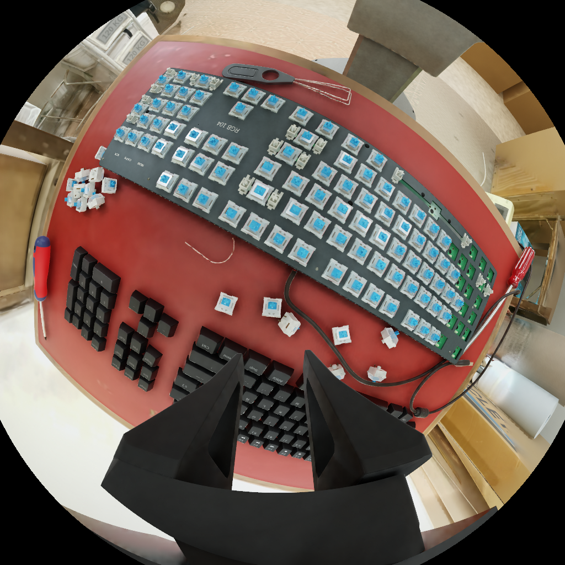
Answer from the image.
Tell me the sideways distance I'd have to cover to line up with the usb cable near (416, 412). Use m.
0.175 meters right

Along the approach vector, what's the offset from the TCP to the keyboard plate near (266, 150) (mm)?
87 millimeters

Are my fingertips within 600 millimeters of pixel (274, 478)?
yes

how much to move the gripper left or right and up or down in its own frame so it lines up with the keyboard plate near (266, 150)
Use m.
0.006 meters left and 0.116 meters up

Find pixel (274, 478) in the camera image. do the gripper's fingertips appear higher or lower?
higher

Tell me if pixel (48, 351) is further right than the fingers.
no

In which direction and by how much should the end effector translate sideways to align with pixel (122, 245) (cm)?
15.0 centimeters left

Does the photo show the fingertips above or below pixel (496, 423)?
above

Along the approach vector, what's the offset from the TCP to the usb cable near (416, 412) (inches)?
1.3 inches

